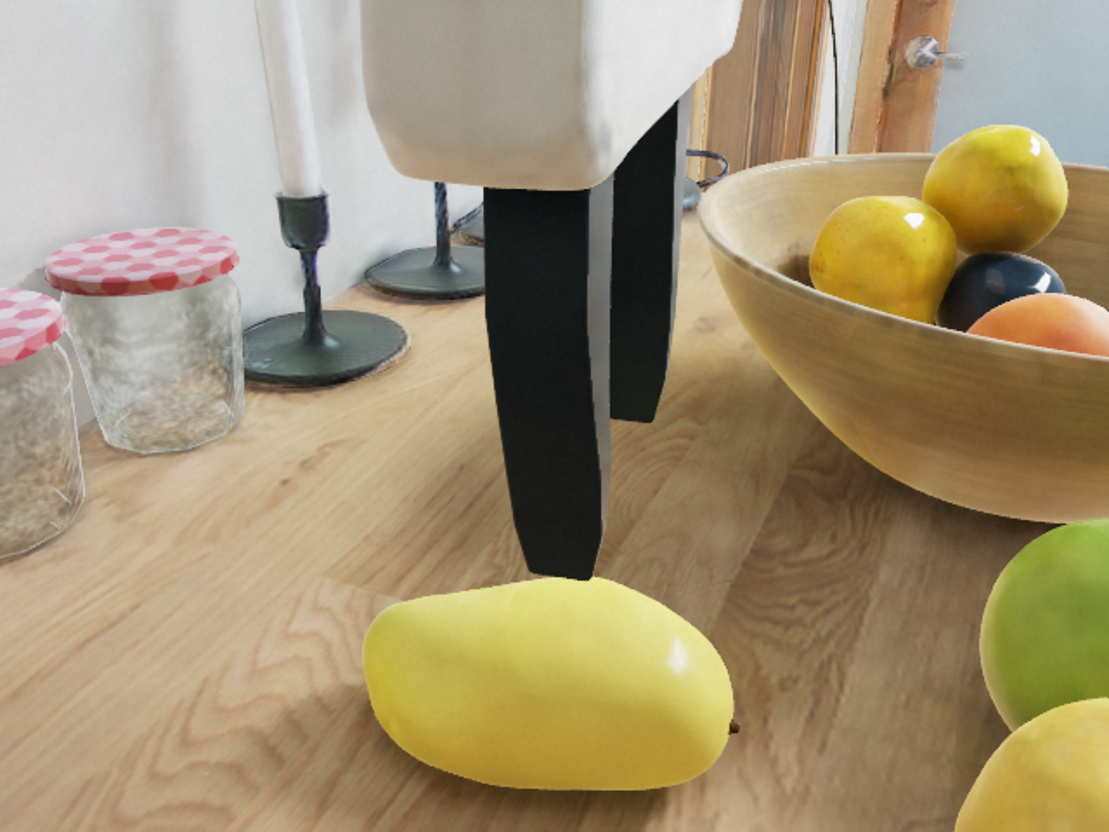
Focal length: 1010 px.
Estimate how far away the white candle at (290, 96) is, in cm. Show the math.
Actual size: about 2.2 cm
Edges: (268, 100), (310, 94)
Size in pixels = sqrt((310 - 268)^2 + (100 - 94)^2) = 42 px
Distance from the camera = focal length * actual size / size in pixels = 1010 * 2.2 / 42 = 52.9 cm
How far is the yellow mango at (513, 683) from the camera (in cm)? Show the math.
Actual size: about 11.1 cm
Edges: (367, 683), (730, 683)
Size in pixels = 730 - 367 = 363 px
Distance from the camera = focal length * actual size / size in pixels = 1010 * 11.1 / 363 = 30.9 cm
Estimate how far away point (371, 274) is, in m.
0.745
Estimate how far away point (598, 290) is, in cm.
19.6
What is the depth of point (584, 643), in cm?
29.4
